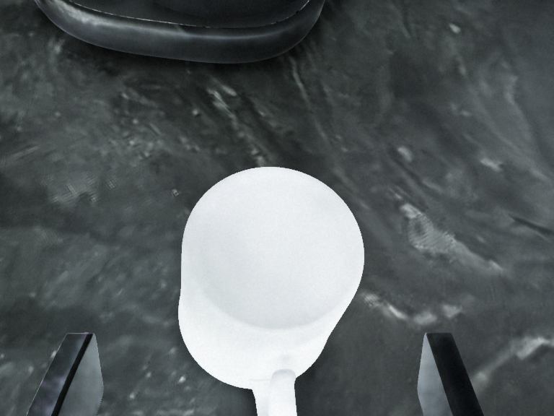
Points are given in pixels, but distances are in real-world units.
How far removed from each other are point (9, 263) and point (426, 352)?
0.680 feet

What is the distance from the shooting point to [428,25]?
372mm

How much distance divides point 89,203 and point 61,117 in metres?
0.05

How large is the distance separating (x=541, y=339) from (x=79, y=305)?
0.734 feet

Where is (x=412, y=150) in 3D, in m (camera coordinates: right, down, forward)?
(0.076, -0.032, 0.330)

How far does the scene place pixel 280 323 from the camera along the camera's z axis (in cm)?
19.3

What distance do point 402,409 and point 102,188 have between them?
0.18m

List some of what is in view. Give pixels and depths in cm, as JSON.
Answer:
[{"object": "white mug", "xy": [241, 250], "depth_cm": 20.3}]

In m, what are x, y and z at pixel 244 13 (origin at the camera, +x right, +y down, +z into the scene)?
(-0.017, -0.103, 0.312)

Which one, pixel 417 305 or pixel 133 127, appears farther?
pixel 133 127

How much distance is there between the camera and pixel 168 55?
32.9 cm

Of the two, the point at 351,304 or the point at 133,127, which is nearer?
the point at 351,304

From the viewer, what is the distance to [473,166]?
33.0 cm

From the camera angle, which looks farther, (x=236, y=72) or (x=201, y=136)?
(x=236, y=72)

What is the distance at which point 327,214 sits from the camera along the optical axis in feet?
0.70

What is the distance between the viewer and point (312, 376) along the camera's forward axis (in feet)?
0.89

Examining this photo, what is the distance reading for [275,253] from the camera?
0.671 feet

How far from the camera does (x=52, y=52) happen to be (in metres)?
0.33
